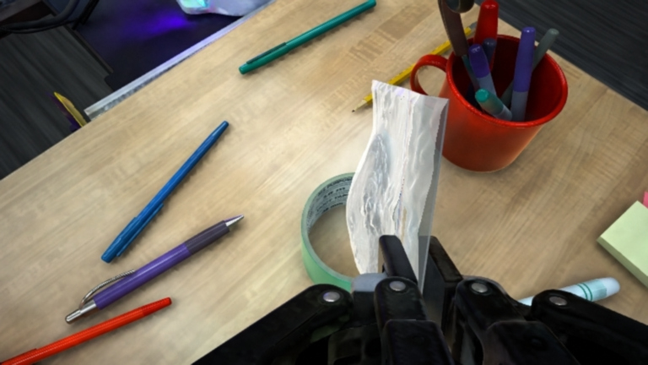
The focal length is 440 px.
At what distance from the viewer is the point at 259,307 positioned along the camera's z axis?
327mm

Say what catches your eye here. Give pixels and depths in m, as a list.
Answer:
- purple pen (195, 242): 0.338 m
- green pen (254, 66): 0.423 m
- blue pen (159, 198): 0.357 m
- grey pen (552, 35): 0.324 m
- red writing utensil (72, 339): 0.306 m

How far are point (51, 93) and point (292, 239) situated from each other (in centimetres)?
162.3

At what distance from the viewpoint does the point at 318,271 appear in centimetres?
30.3

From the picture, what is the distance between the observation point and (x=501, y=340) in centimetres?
9.2

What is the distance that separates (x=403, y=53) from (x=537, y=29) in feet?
5.458

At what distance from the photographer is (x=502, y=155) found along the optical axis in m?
0.352

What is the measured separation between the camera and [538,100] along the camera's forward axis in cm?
36.3

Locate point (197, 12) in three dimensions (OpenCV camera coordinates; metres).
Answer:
(-0.159, -0.214, 0.559)

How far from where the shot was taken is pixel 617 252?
1.127 ft

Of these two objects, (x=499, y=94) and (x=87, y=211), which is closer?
(x=87, y=211)

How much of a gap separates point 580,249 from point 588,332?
28.7cm

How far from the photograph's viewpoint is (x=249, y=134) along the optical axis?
15.62 inches

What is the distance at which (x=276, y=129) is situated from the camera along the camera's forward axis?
40.0 cm

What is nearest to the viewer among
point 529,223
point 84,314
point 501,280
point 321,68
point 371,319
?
point 371,319

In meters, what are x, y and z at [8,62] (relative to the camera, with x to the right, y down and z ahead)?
(-1.182, -0.451, 1.667)

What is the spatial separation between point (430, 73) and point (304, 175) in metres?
0.167

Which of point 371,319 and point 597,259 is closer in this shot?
point 371,319
